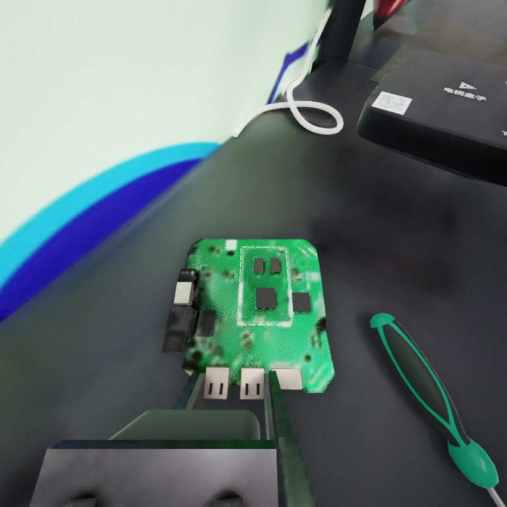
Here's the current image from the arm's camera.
**So is the black box at 450,105 left of the fingers, or right of them?
A. right
B. left**
A. right

**In the wrist-mounted camera's picture, how far above or below the tool's aim does the white cable at 245,121 appear?
A. up by 22.9 cm
B. down by 22.9 cm**
A. up by 22.9 cm

**Determine the axial distance between the fingertips and the black box at 450,105.
A. 1.2 cm
B. 2.5 cm**
B. 2.5 cm

**How far past the fingertips, in the pointing direction, is the white cable at 245,121?
A. 13.0 cm
B. 23.9 cm**
A. 13.0 cm

**If I wanted my jaws lined up with the white cable at 245,121, how far would I slide sideways, in centimetres?**
right by 0.1 cm

**Given the wrist camera frame, should the end effector be moved up or down to point directly at the black box at 450,105?
A. down
B. up**
B. up

